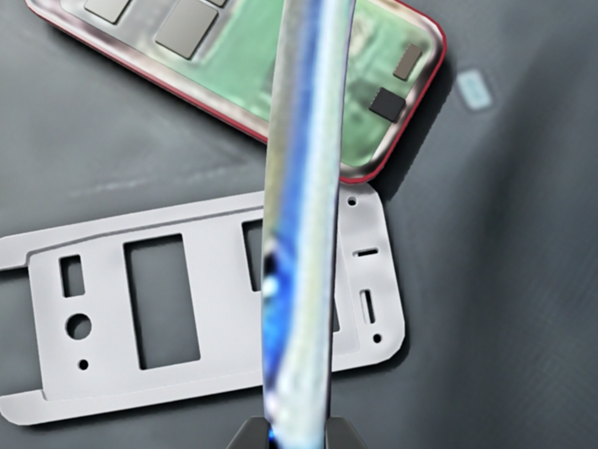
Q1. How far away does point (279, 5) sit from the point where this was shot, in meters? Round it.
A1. 0.21 meters

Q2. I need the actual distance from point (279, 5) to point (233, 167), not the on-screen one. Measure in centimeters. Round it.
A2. 5 centimeters

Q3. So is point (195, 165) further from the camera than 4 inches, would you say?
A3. Yes

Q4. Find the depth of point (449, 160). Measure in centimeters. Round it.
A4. 21 centimeters

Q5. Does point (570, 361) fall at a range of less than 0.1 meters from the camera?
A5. No

